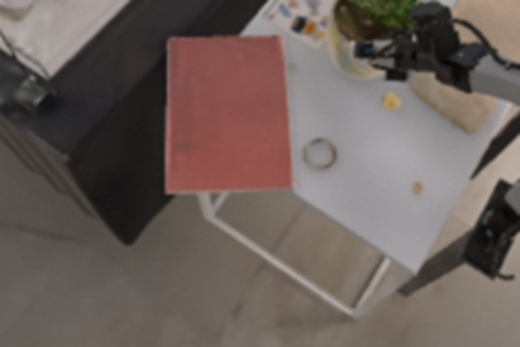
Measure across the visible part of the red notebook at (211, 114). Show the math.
Real size ≈ 25.9 cm
Endpoints: (167, 116), (288, 112)
Size in pixels = √((288 - 167)² + (116 - 112)²) = 121 px
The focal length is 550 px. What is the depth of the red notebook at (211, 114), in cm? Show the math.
Depth = focal length × real size / size in pixels = 550 × 25.9 / 121 = 117.7 cm
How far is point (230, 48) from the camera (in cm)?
125.2
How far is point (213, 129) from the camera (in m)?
1.171
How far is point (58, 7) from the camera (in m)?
1.239
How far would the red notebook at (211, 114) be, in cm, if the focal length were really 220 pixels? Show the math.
Depth = focal length × real size / size in pixels = 220 × 25.9 / 121 = 47.1 cm
